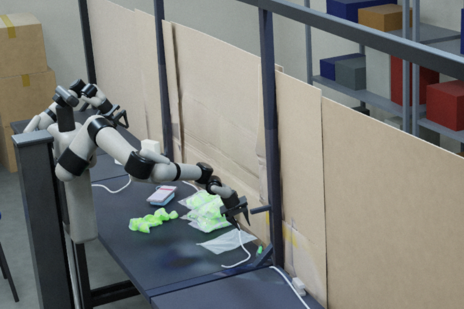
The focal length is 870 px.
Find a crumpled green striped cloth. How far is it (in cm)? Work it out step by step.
Pixel: (153, 221)
Opposite edges: (130, 229), (176, 212)
Span in the image = sqrt((176 - 130)^2 + (229 - 212)^2) = 49 px
Physical span: about 20.1 cm
Depth = focal length * physical span / span in the image = 870 * 20.1 / 49 = 356.9 cm
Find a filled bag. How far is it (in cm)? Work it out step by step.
Pixel: (202, 222)
Opposite edges: (188, 223), (229, 225)
Span in the image = sqrt((229 - 188)^2 + (225 - 223)^2) = 41 px
Physical span: about 15.7 cm
Depth = focal length * physical span / span in the image = 870 * 15.7 / 41 = 333.1 cm
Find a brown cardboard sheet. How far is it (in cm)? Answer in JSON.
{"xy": [292, 117], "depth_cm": 279.3}
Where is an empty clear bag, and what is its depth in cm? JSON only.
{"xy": [222, 244], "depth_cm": 320.6}
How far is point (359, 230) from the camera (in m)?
2.540
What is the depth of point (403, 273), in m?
2.369
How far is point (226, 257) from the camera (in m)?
3.131
